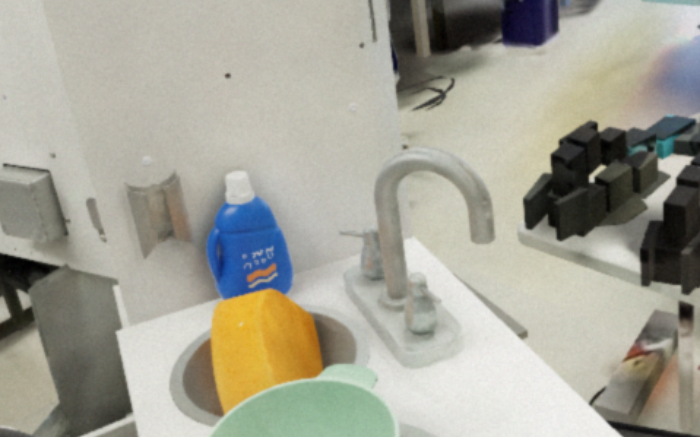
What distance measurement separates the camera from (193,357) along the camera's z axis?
0.745 meters

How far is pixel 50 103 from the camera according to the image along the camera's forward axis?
98.4 cm

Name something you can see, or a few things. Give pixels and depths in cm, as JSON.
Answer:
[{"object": "blue detergent bottle", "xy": [257, 237], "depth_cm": 76.6}, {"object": "tap knob", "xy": [418, 312], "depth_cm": 68.3}, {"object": "tap spout", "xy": [468, 177], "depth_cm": 64.5}]

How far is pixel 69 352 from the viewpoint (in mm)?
1081

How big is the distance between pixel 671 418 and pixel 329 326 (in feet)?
4.249

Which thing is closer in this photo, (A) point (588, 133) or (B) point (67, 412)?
(B) point (67, 412)

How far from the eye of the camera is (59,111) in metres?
0.983

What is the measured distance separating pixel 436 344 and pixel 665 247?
601 millimetres

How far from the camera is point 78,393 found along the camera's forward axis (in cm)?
108.8

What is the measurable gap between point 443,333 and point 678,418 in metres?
1.315

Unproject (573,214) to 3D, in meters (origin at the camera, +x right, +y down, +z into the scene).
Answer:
(0.342, -0.007, 1.278)

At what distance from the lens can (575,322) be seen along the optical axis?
215.2cm

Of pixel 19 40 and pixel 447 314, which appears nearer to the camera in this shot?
pixel 447 314

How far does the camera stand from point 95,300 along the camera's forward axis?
1.124 meters

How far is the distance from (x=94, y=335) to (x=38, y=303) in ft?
0.260

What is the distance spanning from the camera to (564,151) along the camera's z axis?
1.308 m

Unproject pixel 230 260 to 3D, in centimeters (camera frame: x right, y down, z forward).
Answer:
(-10.6, 3.6, 76.9)
